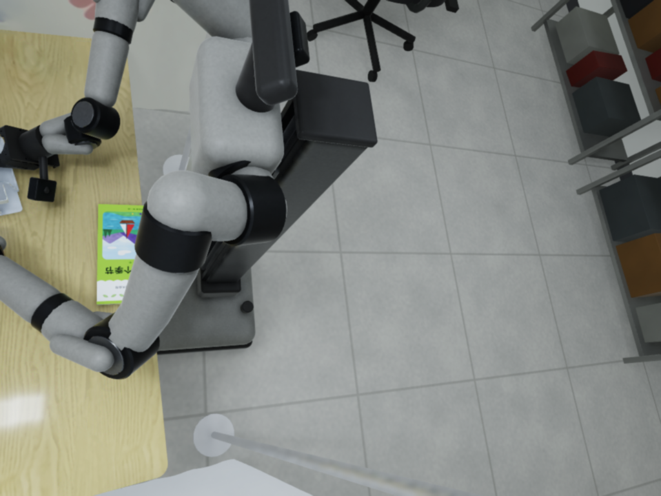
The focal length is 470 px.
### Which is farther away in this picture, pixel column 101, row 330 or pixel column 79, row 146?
pixel column 79, row 146

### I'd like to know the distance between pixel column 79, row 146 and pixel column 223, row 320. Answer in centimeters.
82.0

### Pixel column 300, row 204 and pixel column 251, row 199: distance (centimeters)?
33.9

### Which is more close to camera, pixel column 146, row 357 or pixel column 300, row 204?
pixel column 146, row 357

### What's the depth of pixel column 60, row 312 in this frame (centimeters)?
68.8

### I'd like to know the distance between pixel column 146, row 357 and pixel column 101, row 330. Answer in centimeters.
7.5

